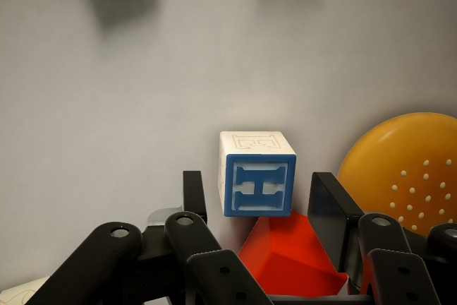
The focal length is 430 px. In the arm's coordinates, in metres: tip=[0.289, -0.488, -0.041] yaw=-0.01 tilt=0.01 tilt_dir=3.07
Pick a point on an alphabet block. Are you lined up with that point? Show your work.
Alphabet block: at (242, 166)
Where the gripper would land: (251, 184)
Offset right in the picture ≈ -0.004 m
Offset up in the picture ≈ 0.008 m
Picture right, in the arm's axes = (cos(yaw), sin(yaw)) = (cos(-0.01), sin(-0.01)) = (1.000, -0.010)
Picture up, in the arm's axes = (-sin(yaw), cos(yaw)) = (0.010, 1.000)
Move = offset right × picture right + offset up × picture up = -0.004 × (1.000, -0.010) + 0.008 × (0.010, 1.000) = (-0.004, 0.008) m
New position = tip + move = (0.289, -0.488) + (-0.004, 0.008) = (0.285, -0.480) m
Length of the move = √((-0.004)² + 0.008²) = 0.009 m
Lined up (within 0.02 m)? 0.009 < 0.02, so yes
